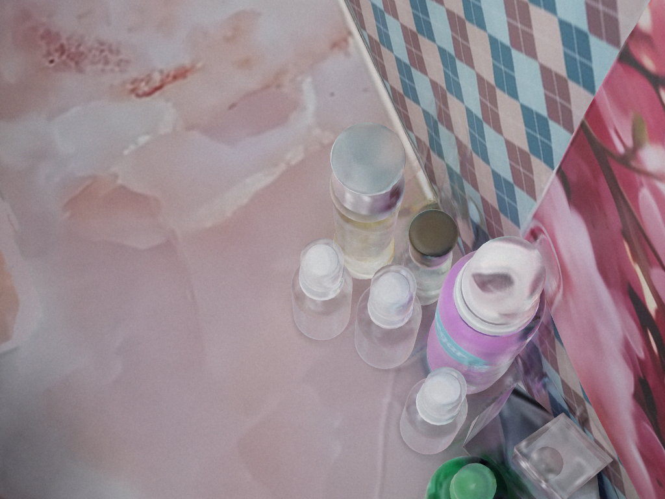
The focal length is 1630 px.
**Report the depth value at the spot at pixel (494, 295). Report lengths in centimetres. Digits only.**
64

**What's the distance between the spot at pixel (459, 333) and the spot at pixel (372, 173) in centimetres? Digits only.**
8

**The spot at pixel (498, 318) to the spot at pixel (467, 341), how far in centimetres? Digits only.**
3

**How far from the camera would you say the spot at pixel (372, 173) is in centimetres? Digits only.**
68

